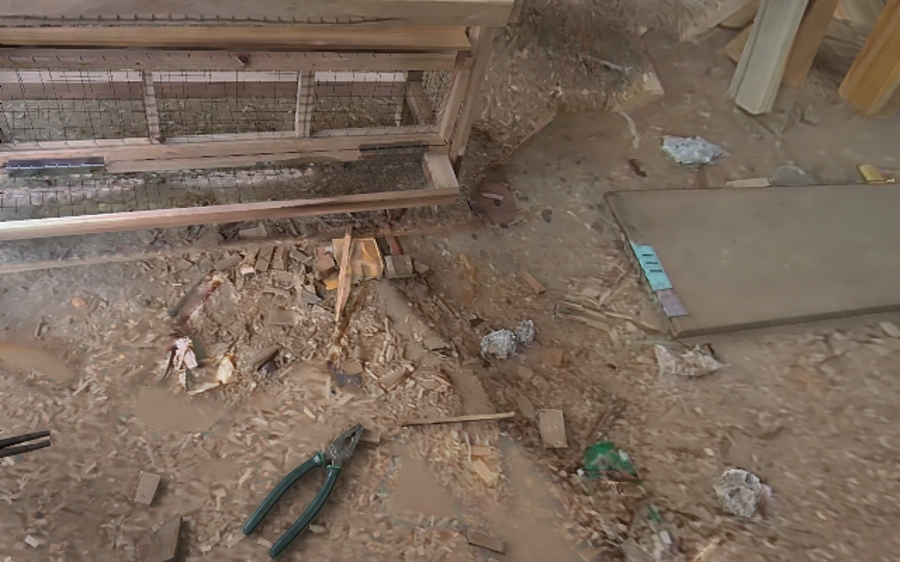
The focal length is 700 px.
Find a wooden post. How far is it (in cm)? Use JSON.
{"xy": [793, 45], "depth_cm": 132.2}
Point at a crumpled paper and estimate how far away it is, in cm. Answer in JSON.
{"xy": [734, 488], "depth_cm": 89.4}
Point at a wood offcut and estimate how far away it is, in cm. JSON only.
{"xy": [141, 496], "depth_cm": 75.7}
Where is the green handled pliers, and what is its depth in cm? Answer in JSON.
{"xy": [317, 461], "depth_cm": 80.9}
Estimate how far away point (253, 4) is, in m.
0.678
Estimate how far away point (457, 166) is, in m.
1.049
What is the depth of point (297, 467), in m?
0.804
